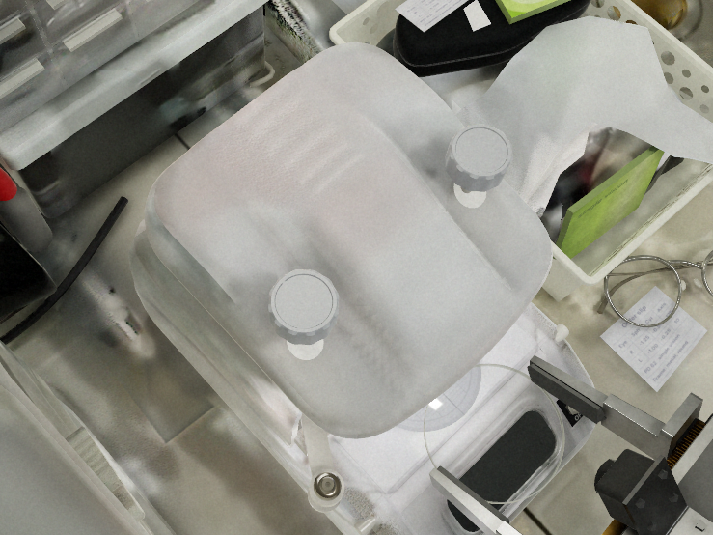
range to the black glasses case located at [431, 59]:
0.598 m
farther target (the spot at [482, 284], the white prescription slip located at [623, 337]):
the white prescription slip located at [623, 337]
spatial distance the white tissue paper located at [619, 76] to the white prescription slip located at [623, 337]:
0.190 m
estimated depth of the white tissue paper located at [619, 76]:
0.606 m
